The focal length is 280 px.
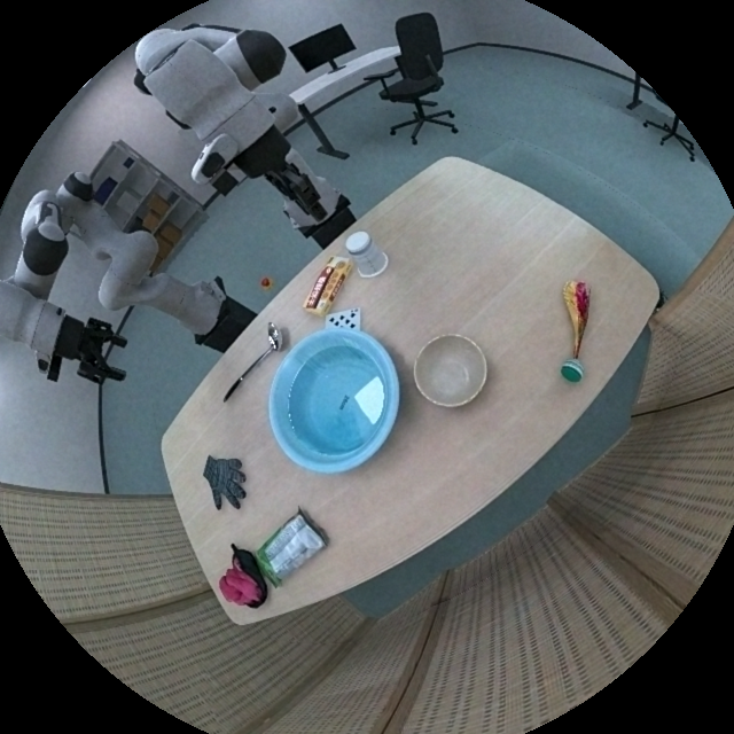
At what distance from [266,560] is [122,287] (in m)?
0.771

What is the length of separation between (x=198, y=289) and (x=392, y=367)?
0.690m

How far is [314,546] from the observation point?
1.494ft

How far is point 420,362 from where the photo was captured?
0.456 m

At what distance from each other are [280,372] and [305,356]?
0.060m

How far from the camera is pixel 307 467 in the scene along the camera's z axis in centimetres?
44.4

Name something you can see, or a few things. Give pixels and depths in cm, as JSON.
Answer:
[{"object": "blue bowl", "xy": [349, 421], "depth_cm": 46.9}, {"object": "colourful feather shuttlecock", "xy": [580, 301], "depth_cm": 38.6}, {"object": "grey knitted glove", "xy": [226, 484], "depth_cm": 59.5}, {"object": "small beige bowl", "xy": [452, 373], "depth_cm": 46.7}]

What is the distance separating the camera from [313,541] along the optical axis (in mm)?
460

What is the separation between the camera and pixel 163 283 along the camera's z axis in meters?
0.604

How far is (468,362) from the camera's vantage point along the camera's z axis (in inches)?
17.92

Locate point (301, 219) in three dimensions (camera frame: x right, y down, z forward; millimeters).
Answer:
(-192, -430, 708)

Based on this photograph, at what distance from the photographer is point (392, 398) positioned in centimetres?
42.0

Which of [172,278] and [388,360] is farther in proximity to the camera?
[172,278]

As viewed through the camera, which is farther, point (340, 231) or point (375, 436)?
point (340, 231)

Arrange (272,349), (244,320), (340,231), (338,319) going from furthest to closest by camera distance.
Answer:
(244,320)
(340,231)
(272,349)
(338,319)

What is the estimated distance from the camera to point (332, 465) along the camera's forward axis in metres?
0.430

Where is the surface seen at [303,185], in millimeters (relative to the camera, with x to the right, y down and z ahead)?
(-81, -232, 291)

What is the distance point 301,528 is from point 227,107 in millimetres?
680
